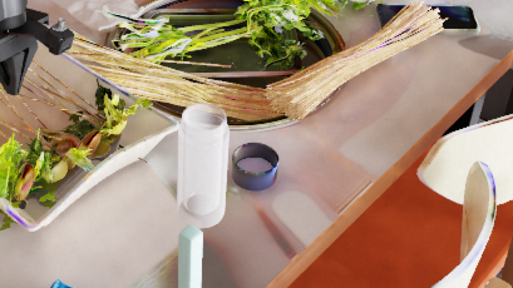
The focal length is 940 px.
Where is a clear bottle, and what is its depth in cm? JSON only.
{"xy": [212, 137], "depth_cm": 112.2}
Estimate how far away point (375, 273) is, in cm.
157.5
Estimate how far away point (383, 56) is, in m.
1.494
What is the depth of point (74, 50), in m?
1.448
